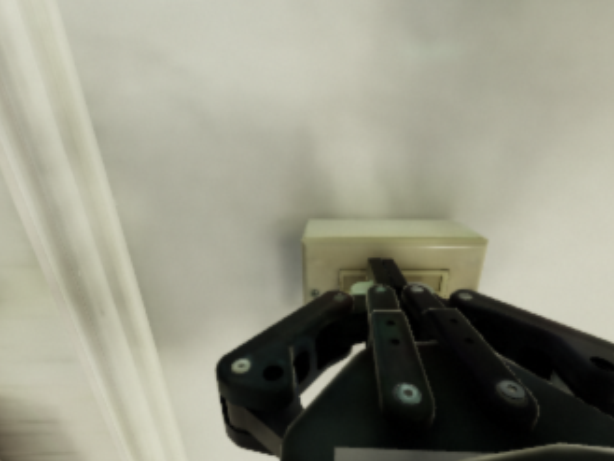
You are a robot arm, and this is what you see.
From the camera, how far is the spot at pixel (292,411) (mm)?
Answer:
Around 74 millimetres
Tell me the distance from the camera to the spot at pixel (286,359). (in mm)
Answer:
Around 81 millimetres
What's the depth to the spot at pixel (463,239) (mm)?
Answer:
Around 165 millimetres
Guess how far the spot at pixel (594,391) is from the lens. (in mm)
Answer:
Around 69 millimetres
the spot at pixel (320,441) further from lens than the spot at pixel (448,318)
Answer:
No
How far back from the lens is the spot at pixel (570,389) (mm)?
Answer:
Around 75 millimetres
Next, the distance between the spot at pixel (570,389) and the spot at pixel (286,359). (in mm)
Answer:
Around 84 millimetres
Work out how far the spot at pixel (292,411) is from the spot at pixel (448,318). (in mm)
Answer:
Around 57 millimetres
